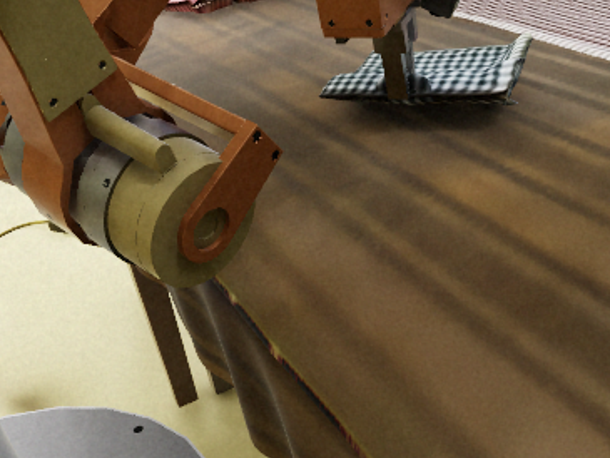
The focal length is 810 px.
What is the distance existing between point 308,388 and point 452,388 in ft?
0.23

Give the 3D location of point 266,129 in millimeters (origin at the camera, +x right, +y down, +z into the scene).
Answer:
(-33, -85, 703)

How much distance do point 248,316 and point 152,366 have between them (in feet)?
4.07

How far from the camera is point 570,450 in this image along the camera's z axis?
333mm

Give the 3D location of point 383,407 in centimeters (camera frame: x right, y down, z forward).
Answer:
(3.6, 8.3, 37.6)

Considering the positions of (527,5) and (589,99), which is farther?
(527,5)

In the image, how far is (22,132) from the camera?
14.00 inches

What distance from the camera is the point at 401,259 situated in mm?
484

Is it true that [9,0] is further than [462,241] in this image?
No

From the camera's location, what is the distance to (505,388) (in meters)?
0.37

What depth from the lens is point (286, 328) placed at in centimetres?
44.4

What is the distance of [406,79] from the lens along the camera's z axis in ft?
2.03

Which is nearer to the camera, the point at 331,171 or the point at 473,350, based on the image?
the point at 473,350

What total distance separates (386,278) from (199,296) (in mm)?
189

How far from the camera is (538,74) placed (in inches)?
27.97

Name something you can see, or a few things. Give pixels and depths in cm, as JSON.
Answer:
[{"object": "folded checked towel", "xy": [435, 74], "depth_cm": 64.2}]

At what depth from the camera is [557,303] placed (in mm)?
421

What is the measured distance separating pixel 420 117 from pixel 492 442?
14.66 inches
